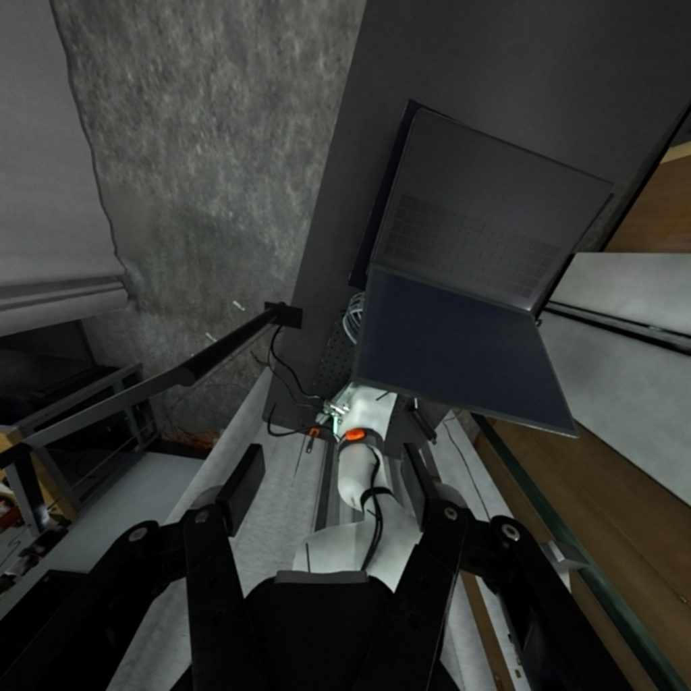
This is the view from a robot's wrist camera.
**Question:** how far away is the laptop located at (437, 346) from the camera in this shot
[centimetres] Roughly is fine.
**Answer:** 31 centimetres

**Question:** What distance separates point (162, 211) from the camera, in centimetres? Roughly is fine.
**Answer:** 132 centimetres

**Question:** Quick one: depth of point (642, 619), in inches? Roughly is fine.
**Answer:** 34 inches

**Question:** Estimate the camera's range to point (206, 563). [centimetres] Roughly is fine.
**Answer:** 6 centimetres

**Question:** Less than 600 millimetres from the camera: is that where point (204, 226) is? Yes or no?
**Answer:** no

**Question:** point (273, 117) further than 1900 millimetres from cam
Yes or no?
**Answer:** no

